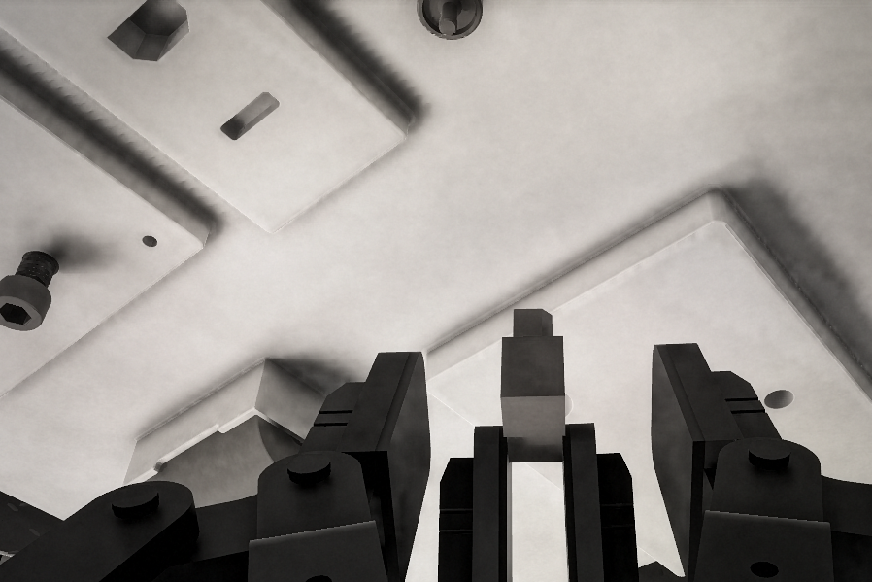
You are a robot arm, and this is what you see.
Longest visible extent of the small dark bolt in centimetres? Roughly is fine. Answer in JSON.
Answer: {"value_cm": 2}
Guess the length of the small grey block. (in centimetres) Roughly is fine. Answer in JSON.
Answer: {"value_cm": 3}
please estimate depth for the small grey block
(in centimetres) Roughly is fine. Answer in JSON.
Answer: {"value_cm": 19}
